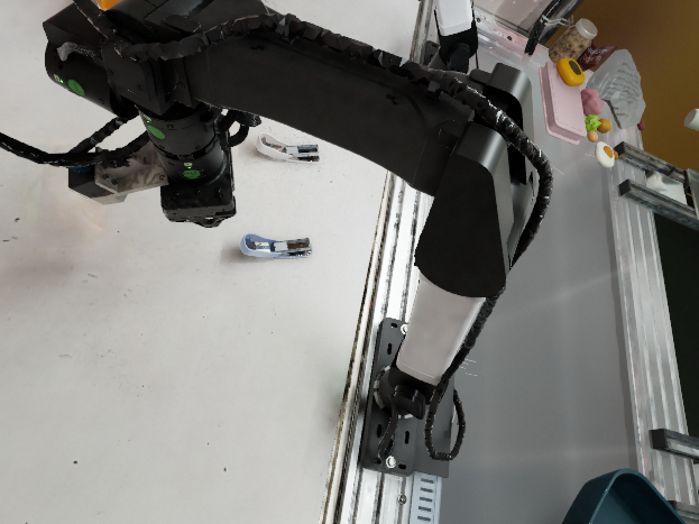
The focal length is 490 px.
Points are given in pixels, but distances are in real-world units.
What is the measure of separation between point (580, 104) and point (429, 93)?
0.95 m

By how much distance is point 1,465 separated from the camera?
0.49 meters

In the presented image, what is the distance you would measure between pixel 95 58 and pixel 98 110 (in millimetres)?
377

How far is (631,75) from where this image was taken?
3.714 ft

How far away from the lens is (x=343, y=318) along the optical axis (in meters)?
0.69

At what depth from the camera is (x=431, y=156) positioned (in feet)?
0.92

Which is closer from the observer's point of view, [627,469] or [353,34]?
[627,469]

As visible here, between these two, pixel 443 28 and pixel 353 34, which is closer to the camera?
pixel 443 28

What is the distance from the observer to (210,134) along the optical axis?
41.1 cm

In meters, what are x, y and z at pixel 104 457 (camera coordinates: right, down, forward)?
(-0.260, 0.208, 0.527)

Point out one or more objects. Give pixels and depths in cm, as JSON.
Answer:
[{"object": "blue stapler", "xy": [303, 249], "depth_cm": 69.6}, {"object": "pink case", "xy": [558, 134], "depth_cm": 103.4}, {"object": "plastic bag", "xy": [619, 82], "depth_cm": 113.7}, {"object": "white stapler", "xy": [294, 152], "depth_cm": 75.8}, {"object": "toy fried egg", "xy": [607, 161], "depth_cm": 104.0}, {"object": "pink lumpy toy", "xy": [589, 97], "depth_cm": 108.8}]

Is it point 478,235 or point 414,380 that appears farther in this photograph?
point 414,380

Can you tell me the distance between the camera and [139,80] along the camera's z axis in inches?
12.43

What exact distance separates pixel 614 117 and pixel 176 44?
1137 mm

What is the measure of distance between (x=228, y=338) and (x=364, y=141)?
39.7 cm

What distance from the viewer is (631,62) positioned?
1121 mm

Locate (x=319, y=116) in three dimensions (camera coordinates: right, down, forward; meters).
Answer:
(-0.019, -0.091, 0.306)

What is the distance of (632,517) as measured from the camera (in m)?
0.72
